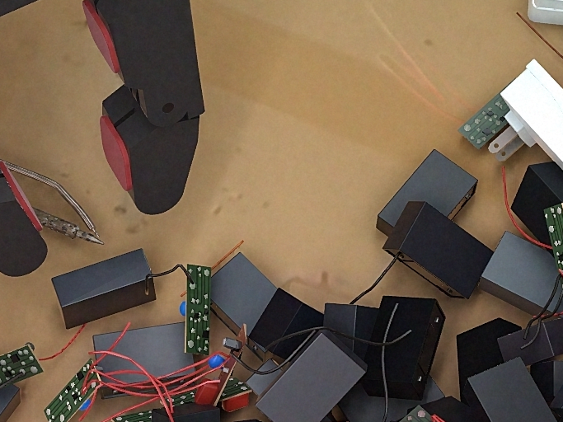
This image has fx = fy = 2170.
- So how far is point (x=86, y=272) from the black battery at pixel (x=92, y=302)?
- 1.5 centimetres
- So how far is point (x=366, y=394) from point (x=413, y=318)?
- 4.4 centimetres
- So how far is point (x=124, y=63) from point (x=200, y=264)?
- 16.1 centimetres
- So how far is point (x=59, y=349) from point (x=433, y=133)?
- 22.4 centimetres
